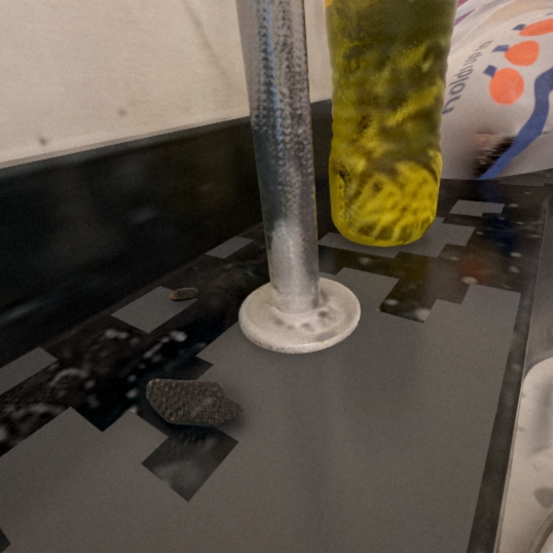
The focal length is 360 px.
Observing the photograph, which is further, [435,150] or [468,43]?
[468,43]

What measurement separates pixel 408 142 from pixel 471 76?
0.438ft

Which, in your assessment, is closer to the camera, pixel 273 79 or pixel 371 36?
pixel 273 79

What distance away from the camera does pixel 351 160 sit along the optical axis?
191mm

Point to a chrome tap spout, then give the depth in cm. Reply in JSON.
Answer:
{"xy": [290, 188], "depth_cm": 12.2}

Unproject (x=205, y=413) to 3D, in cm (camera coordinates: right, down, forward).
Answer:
(-2.1, 4.1, 11.1)

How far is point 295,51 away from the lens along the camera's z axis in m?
0.104

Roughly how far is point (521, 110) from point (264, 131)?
223 mm

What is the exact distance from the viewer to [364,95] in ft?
0.565

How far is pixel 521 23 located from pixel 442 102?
16.6cm

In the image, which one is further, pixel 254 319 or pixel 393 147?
pixel 393 147

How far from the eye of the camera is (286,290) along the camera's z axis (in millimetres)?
142

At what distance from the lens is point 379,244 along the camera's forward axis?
209 millimetres

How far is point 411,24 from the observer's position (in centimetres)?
15.3

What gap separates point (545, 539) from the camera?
194mm

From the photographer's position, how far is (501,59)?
0.249 m

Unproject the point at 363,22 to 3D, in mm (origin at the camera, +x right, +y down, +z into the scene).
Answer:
(39, -113, 157)
